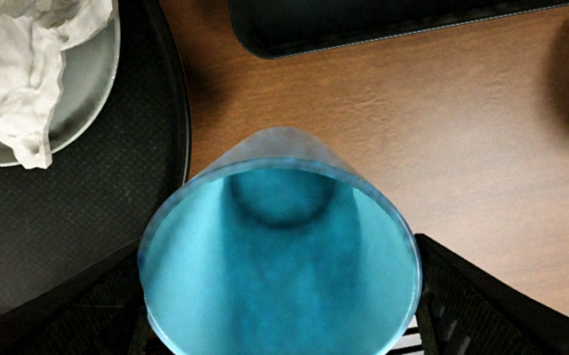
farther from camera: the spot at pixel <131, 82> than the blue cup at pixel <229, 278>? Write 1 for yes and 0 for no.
1
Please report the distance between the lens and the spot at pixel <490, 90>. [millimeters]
239 millimeters
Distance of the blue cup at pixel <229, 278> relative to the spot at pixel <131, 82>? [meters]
0.16 meters
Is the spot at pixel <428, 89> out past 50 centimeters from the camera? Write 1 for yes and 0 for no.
0
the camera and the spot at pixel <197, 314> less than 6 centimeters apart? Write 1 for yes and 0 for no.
0
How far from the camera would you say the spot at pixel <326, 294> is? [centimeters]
12 centimeters
